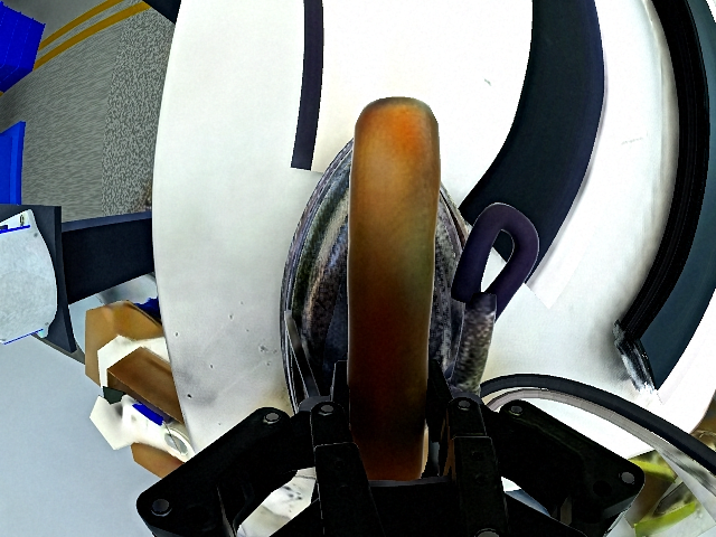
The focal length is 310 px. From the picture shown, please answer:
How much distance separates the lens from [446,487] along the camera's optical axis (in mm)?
64

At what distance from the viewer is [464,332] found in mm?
151

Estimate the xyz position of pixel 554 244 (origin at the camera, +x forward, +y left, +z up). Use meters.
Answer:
(0.228, -0.165, 0.020)

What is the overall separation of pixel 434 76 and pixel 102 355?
1022 mm

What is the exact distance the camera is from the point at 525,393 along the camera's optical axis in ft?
0.719

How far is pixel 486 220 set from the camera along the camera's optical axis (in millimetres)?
143

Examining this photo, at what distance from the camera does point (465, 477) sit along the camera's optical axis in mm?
60

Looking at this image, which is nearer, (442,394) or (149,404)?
(442,394)

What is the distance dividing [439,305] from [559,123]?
18.7 cm

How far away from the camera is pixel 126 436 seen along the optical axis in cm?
52.0

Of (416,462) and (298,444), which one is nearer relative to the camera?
(298,444)

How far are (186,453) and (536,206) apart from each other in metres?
0.724

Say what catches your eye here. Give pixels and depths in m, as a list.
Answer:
- black cord [555, 383]: 0.201 m
- brown cardboard [102, 324]: 0.673 m

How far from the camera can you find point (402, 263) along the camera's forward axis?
102mm

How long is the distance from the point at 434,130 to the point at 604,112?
23.3 centimetres

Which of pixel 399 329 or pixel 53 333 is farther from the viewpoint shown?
pixel 53 333

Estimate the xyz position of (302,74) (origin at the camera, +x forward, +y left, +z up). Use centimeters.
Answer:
(21.2, 4.4, 15.3)

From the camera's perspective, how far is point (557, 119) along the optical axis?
0.669 ft
